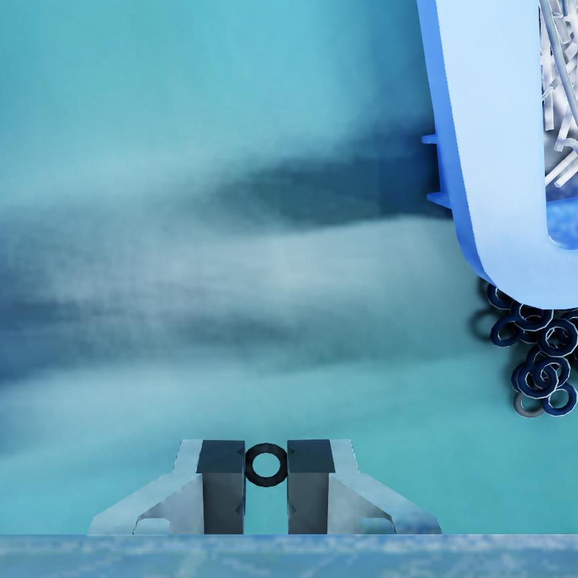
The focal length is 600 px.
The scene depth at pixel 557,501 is 202 mm.
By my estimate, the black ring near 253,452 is 137 mm from the camera.
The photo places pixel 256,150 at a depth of 171 mm.
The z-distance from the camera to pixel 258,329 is 184 mm.
